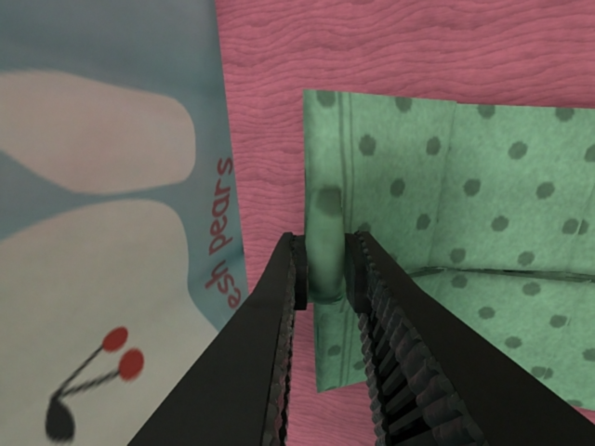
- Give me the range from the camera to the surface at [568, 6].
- From where the picture was taken, the surface at [568, 6] is about 12.4 centimetres away.
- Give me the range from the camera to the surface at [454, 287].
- From where the picture was taken, the surface at [454, 287] is about 15.0 centimetres away.
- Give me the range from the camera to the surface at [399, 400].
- From where the picture was taken, the surface at [399, 400] is about 6.3 centimetres away.
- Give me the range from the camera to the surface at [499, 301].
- From where the picture was taken, the surface at [499, 301] is about 14.8 centimetres away.
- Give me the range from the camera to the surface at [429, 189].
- From where the picture was taken, the surface at [429, 189] is about 12.6 centimetres away.
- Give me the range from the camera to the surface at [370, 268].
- From where the picture was taken, the surface at [370, 268] is about 7.3 centimetres away.
